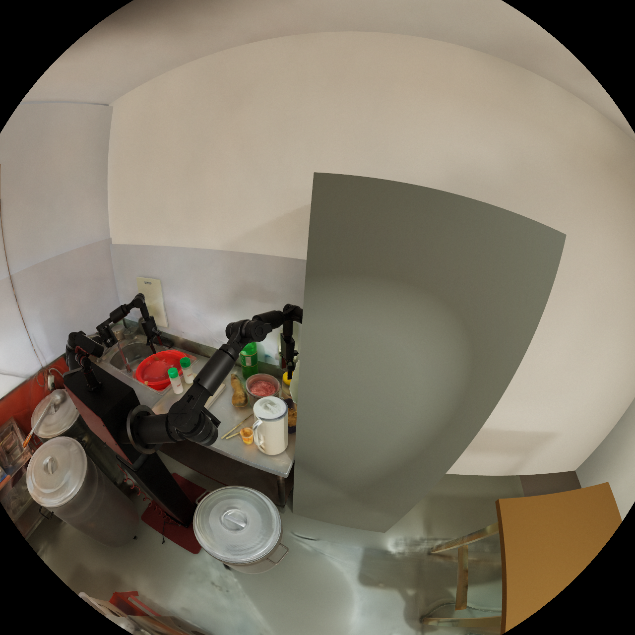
**Which is the far one, pixel (90,373) or the white plastic container located at (269,438)?**
white plastic container located at (269,438)

**Report the depth value at the tall lidded cylindrical container located at (100,504). Use millimetres. Leave out the unit.**
680

**I need to know which is nearer the camera, the lidded metal container located at (274,557) or pixel (192,526).**
lidded metal container located at (274,557)

**What is the true 3D distance from the white plastic container located at (269,438) to the tall lidded cylindrical container located at (100,504) in millimetres? Leave out the unit.**
1037

